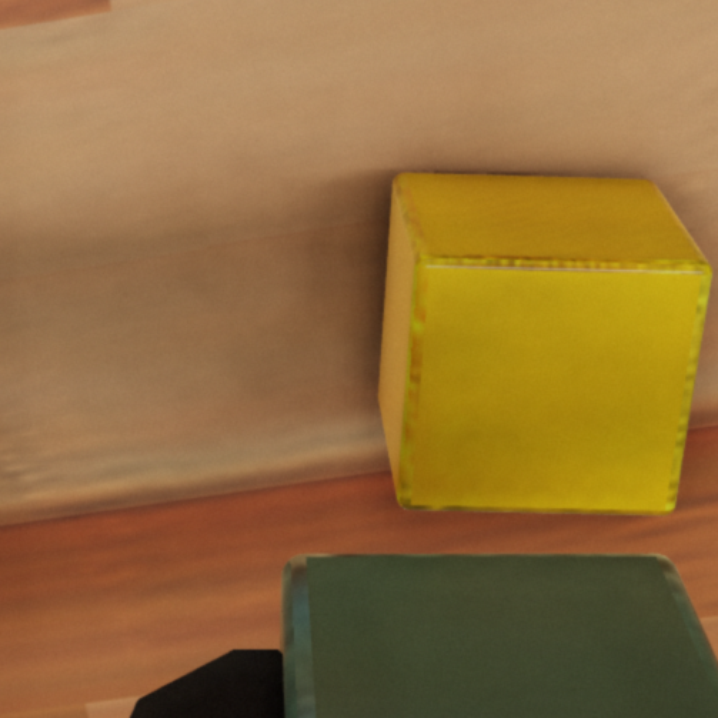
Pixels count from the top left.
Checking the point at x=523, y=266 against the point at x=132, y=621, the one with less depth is the point at x=523, y=266.
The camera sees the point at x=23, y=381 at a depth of 19.8 cm.
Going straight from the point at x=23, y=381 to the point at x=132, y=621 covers 3.6 cm.
